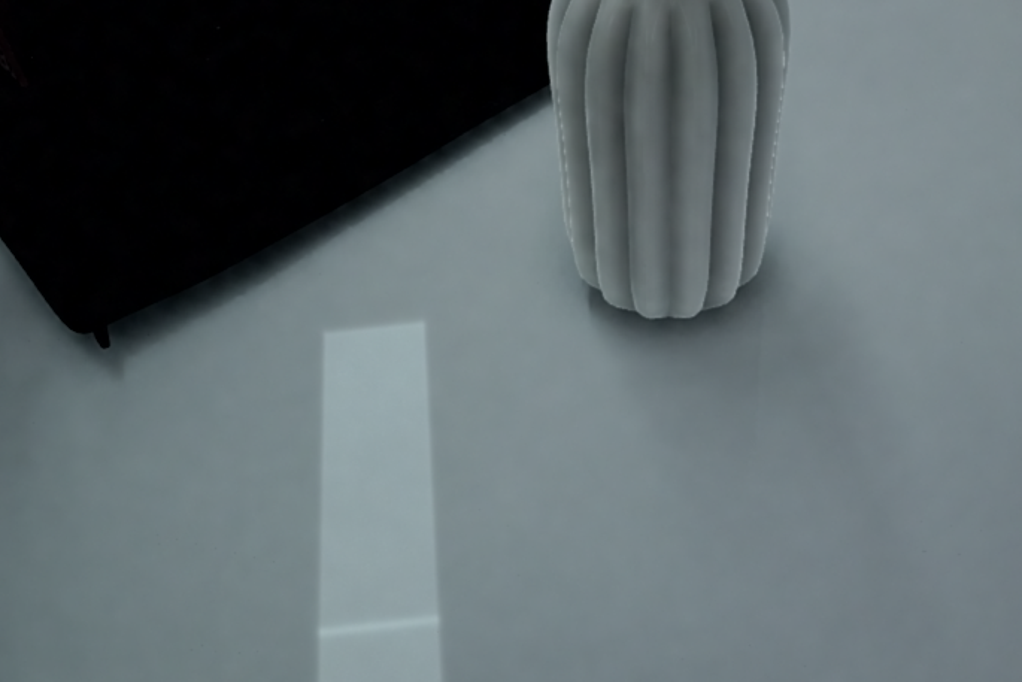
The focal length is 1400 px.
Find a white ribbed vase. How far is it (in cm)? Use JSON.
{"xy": [698, 203], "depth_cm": 35.7}
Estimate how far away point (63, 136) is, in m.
0.468
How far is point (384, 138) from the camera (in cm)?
45.1
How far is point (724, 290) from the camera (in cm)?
38.9
